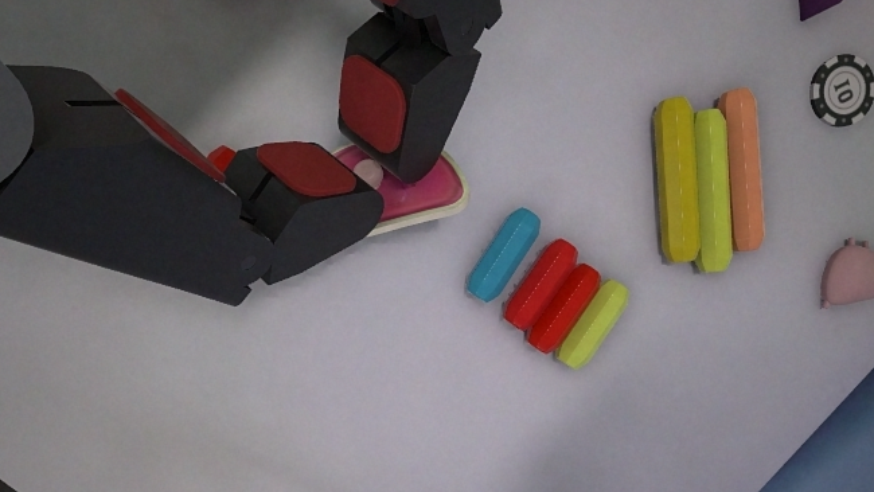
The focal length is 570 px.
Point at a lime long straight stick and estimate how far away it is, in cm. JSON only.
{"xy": [713, 221], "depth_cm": 30.1}
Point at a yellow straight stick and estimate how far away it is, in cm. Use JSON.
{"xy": [685, 217], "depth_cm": 29.8}
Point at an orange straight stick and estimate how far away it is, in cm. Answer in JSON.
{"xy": [752, 217], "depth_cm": 30.4}
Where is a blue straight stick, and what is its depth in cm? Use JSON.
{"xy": [508, 252], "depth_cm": 28.7}
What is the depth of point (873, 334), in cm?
34.4
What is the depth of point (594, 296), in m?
0.30
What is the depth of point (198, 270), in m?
0.18
